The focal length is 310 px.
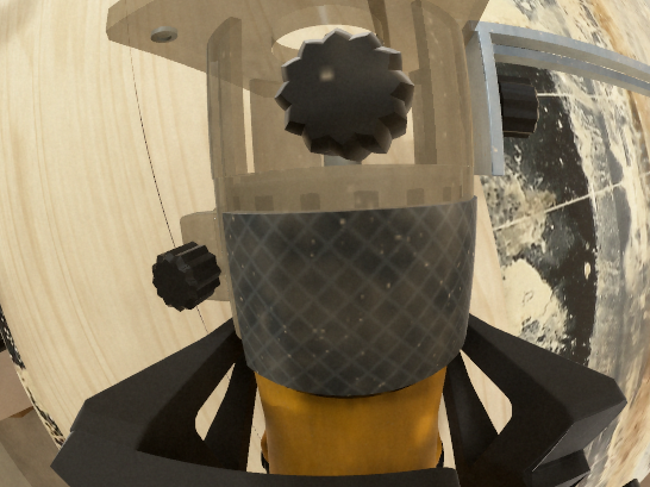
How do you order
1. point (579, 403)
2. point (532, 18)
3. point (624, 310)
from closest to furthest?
point (579, 403) → point (532, 18) → point (624, 310)

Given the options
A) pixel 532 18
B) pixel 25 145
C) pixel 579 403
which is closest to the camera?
pixel 579 403

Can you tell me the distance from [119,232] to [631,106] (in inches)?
19.40

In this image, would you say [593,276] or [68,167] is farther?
[593,276]

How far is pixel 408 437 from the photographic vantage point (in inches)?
2.98

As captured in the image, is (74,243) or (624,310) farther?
(624,310)

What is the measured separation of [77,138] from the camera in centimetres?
14.7

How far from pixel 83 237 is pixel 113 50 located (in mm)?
126

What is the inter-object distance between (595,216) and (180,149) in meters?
0.33

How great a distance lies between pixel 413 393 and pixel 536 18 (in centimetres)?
32.2

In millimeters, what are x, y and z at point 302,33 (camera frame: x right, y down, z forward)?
(-13, -126, 156)

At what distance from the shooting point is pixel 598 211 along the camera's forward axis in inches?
7.97

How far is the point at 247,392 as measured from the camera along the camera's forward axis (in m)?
0.09

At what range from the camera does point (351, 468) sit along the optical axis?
0.07 metres

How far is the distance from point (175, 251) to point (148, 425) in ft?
0.15

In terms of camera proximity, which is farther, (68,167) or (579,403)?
(68,167)

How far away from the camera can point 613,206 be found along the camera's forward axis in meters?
0.20

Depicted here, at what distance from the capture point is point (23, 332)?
15.2 cm

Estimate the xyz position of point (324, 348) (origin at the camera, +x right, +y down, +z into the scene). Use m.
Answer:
(0.000, 0.021, 0.060)

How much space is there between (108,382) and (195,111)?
187 millimetres

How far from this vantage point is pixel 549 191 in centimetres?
19.6

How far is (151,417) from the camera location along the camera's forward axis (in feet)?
0.14

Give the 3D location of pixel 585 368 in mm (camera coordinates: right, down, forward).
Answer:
(58, 27, 47)
